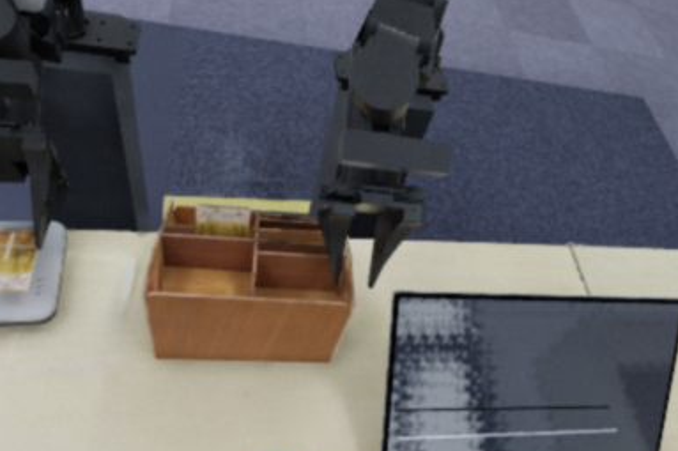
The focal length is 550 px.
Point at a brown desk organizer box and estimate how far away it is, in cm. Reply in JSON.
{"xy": [232, 276], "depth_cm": 61.7}
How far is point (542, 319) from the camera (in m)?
0.59
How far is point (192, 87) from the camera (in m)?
1.88
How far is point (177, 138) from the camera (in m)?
1.74
